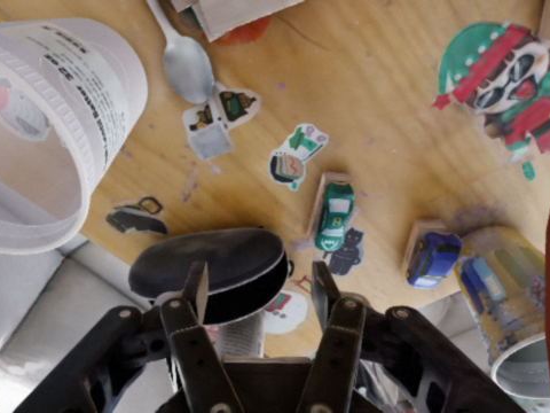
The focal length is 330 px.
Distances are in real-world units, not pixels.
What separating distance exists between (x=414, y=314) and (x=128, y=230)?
30.2cm

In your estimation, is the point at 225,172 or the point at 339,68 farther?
the point at 225,172

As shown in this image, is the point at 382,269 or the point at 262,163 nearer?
the point at 262,163

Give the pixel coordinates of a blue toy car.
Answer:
(440, 260)

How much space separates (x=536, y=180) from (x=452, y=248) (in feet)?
0.30

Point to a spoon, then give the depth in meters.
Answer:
[186,72], 0.248 meters

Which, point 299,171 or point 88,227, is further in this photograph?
point 88,227

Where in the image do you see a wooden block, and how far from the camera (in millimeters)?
(340, 178), 298 millimeters

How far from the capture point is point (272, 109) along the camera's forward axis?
27.2 cm

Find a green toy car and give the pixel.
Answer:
(334, 208)

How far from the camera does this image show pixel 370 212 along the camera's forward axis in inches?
13.07

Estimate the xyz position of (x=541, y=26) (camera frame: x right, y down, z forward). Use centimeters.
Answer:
(17.6, -11.9, 23.7)

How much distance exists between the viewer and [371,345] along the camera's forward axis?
13.5 cm

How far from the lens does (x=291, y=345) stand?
0.47 meters

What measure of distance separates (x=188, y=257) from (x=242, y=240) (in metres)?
0.05

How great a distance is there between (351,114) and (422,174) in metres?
0.09

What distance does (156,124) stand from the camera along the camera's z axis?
0.28 meters

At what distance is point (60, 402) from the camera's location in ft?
0.29

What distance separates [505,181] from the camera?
1.020 ft

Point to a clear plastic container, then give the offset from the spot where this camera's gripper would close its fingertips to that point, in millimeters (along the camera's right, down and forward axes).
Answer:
(17, 137), offset (-174, -86, 39)

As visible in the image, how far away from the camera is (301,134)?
28.4 centimetres

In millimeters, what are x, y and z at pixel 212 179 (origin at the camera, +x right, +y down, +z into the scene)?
(-60, -25, 311)
